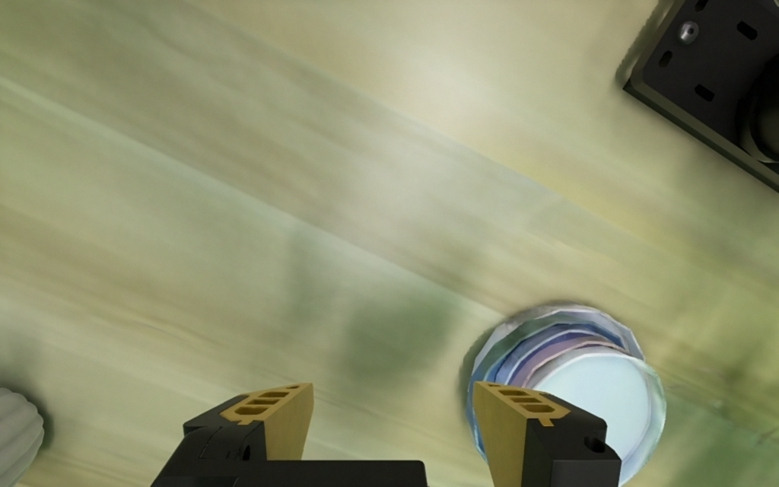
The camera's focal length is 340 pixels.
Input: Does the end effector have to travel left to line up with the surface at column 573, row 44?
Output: no
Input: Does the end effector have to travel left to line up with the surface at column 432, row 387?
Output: no
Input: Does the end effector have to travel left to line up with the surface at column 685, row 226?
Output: no
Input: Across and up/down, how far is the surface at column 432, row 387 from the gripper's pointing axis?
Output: 1.4in right; 2.6in down
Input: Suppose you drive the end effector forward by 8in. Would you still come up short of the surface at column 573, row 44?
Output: no
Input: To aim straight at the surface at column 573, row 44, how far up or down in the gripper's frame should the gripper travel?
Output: 7.8in up
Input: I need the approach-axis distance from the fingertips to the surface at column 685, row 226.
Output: 4.2in
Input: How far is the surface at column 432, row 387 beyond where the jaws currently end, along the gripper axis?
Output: 4.2in
